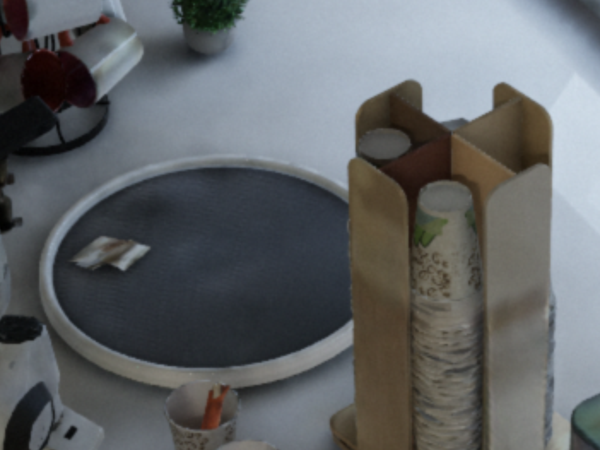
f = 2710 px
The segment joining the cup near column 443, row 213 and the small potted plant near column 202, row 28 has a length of 106 centimetres.
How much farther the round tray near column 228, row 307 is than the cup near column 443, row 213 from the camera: 54 centimetres.
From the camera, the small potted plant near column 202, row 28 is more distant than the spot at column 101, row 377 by 51 centimetres.
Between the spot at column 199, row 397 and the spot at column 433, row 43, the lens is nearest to the spot at column 199, row 397.
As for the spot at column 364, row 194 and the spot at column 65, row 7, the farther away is the spot at column 65, row 7.
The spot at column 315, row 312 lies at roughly 342 centimetres from the camera.
